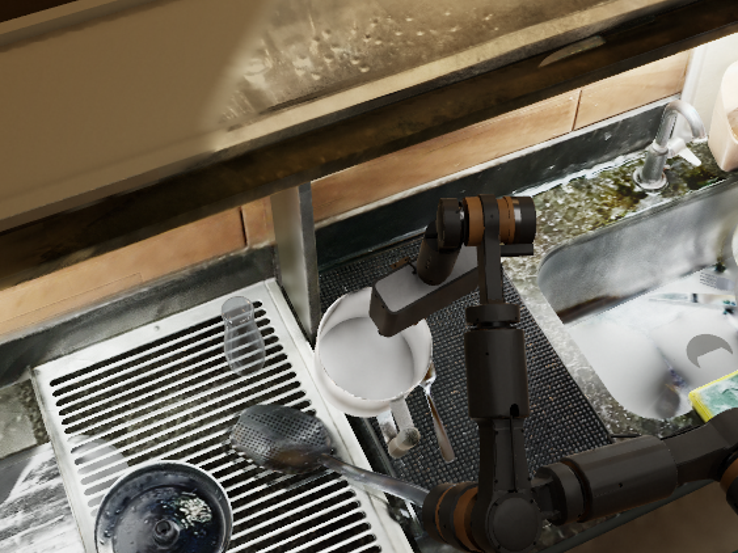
<question>Estimate the true distance between the red handled knife seen at (x=675, y=295) and the metal drying rack seen at (x=57, y=437).</question>
<answer>3.5 feet or so.</answer>
<question>Depth to the red handled knife seen at (x=675, y=295), please.</question>
<answer>The depth is 6.2 feet.</answer>
<question>Find the distance between the metal drying rack seen at (x=57, y=437) and the camera.</question>
<answer>It's roughly 5.0 feet from the lens.</answer>
<question>Judging from the image, how far is the straining spoon seen at (x=290, y=442) from the white cup seen at (x=341, y=372)?</question>
<answer>Roughly 0.5 feet in a straight line.</answer>
<question>Can you tell how far the round dark container seen at (x=151, y=519) is from the camera?</question>
<answer>4.7 feet, roughly.</answer>
<question>distance camera the straining spoon seen at (x=290, y=442)</question>
<answer>Looks like 4.9 feet.</answer>
